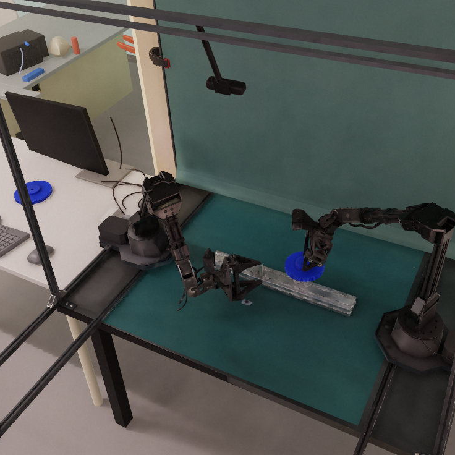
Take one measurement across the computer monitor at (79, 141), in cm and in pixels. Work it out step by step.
Real size ≈ 60.9 cm
Endpoints: (6, 98), (130, 172)
Size in pixels = sqrt((130 - 6)^2 + (172 - 98)^2) = 144 px
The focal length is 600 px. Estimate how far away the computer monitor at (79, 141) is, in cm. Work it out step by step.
Depth = focal length * real size / size in pixels = 600 * 60.9 / 144 = 253.8 cm
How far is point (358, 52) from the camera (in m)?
1.78
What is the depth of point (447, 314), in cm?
181.1
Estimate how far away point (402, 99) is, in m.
1.79
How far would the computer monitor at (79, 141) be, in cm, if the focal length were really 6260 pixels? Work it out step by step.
Depth = focal length * real size / size in pixels = 6260 * 60.9 / 144 = 2647.5 cm
